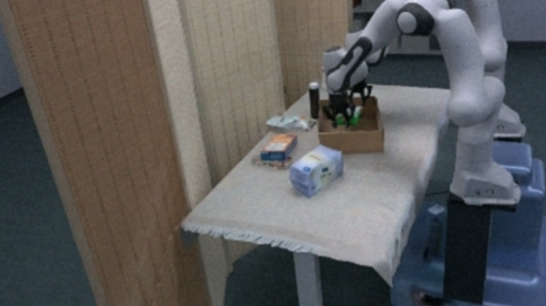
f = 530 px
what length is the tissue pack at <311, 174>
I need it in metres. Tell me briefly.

I'd guess 0.23 meters.

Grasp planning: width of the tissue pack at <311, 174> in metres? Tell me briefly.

Something like 0.13 meters.

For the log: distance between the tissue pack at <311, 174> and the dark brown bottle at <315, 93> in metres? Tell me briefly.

I get 0.66 meters.

